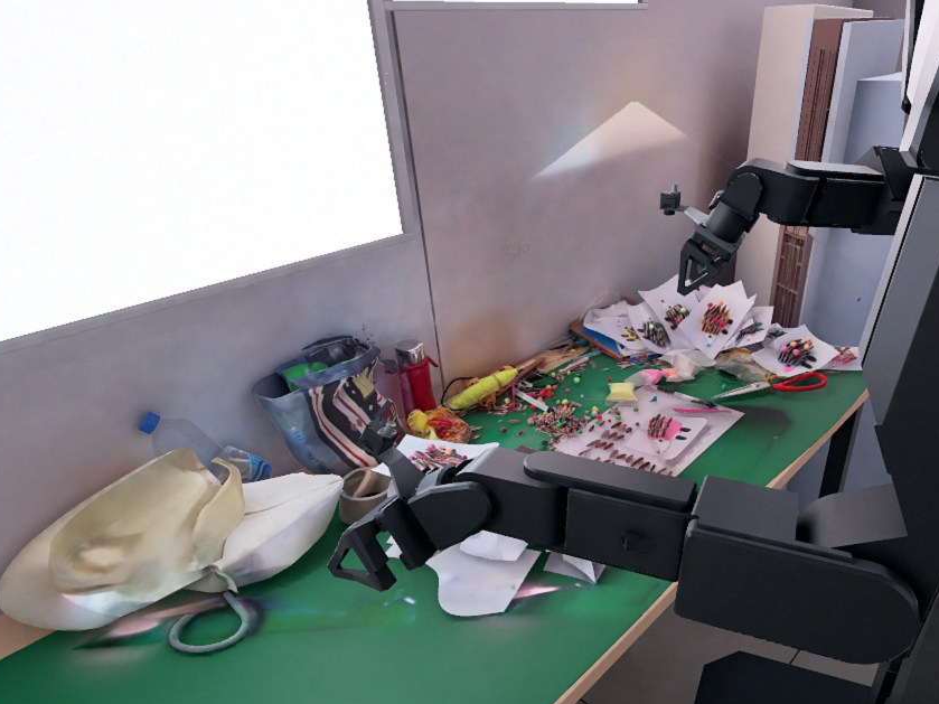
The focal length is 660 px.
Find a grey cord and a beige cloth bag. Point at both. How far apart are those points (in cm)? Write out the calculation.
Grey cord: at (240, 608), depth ≈ 82.4 cm
Beige cloth bag: at (97, 581), depth ≈ 81.4 cm
Difference across the image ≈ 17.5 cm
Depth difference = 82.4 − 81.4 = 1.0 cm
Total distance = √(difference across the image² + depth difference²) = √(17.5² + 1.0²) = 17.5 cm
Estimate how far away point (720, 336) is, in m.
1.371
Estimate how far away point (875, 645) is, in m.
0.463
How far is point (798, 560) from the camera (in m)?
0.460
